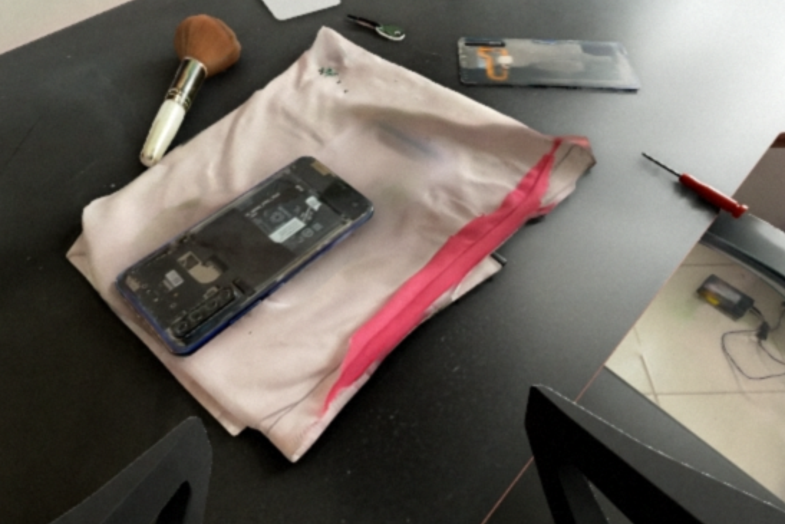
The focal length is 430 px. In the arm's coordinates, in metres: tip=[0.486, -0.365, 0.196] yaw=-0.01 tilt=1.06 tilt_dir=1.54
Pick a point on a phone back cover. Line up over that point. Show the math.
Phone back cover: at (557, 65)
Going straight down, the gripper lands at: (364, 483)
Gap right in the image ≈ 0.197 m
Gap up in the image ≈ 0.341 m
Image right, in the arm's axes = (cos(yaw), sin(yaw)) = (cos(-0.01), sin(-0.01)) = (1.000, -0.010)
Image up, in the arm's axes = (-sin(yaw), cos(yaw)) = (0.010, 1.000)
Move = gap right · image right + gap up · image up = 0.197 · (1.000, -0.010) + 0.341 · (0.010, 1.000) = (0.200, 0.339) m
New position = tip + move = (0.486, -0.365) + (0.200, 0.339) = (0.686, -0.026) m
Distance to move = √(0.200² + 0.339²) = 0.394 m
Lined up before moving (within 0.02 m)? 0.394 ≥ 0.02, so no
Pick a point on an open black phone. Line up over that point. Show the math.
Open black phone: at (299, 207)
Going straight down, the gripper lands at: (364, 483)
Gap right in the image ≈ -0.034 m
Gap up in the image ≈ 0.176 m
Image right, in the arm's axes = (cos(yaw), sin(yaw)) = (cos(-0.01), sin(-0.01)) = (1.000, -0.010)
Image up, in the arm's axes = (-sin(yaw), cos(yaw)) = (0.010, 1.000)
Move = gap right · image right + gap up · image up = -0.034 · (1.000, -0.010) + 0.176 · (0.010, 1.000) = (-0.032, 0.176) m
New position = tip + move = (0.486, -0.365) + (-0.032, 0.176) = (0.454, -0.189) m
Distance to move = √((-0.032)² + 0.176²) = 0.179 m
Lined up before moving (within 0.02 m)? 0.179 ≥ 0.02, so no
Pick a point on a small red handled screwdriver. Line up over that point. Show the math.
Small red handled screwdriver: at (693, 183)
Going straight down, the gripper lands at: (364, 483)
Gap right in the image ≈ 0.252 m
Gap up in the image ≈ 0.187 m
Image right, in the arm's axes = (cos(yaw), sin(yaw)) = (cos(-0.01), sin(-0.01)) = (1.000, -0.010)
Image up, in the arm's axes = (-sin(yaw), cos(yaw)) = (0.010, 1.000)
Move = gap right · image right + gap up · image up = 0.252 · (1.000, -0.010) + 0.187 · (0.010, 1.000) = (0.254, 0.184) m
New position = tip + move = (0.486, -0.365) + (0.254, 0.184) = (0.740, -0.181) m
Distance to move = √(0.254² + 0.184²) = 0.314 m
Lined up before moving (within 0.02 m)? 0.314 ≥ 0.02, so no
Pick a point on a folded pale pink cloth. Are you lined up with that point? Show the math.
Folded pale pink cloth: at (421, 259)
Going straight down, the gripper lands at: (364, 483)
Gap right in the image ≈ 0.045 m
Gap up in the image ≈ 0.133 m
Image right, in the arm's axes = (cos(yaw), sin(yaw)) = (cos(-0.01), sin(-0.01)) = (1.000, -0.010)
Image up, in the arm's axes = (-sin(yaw), cos(yaw)) = (0.010, 1.000)
Move = gap right · image right + gap up · image up = 0.045 · (1.000, -0.010) + 0.133 · (0.010, 1.000) = (0.046, 0.133) m
New position = tip + move = (0.486, -0.365) + (0.046, 0.133) = (0.532, -0.232) m
Distance to move = √(0.046² + 0.133²) = 0.141 m
Lined up (within 0.02 m)? 0.141 ≥ 0.02, so no
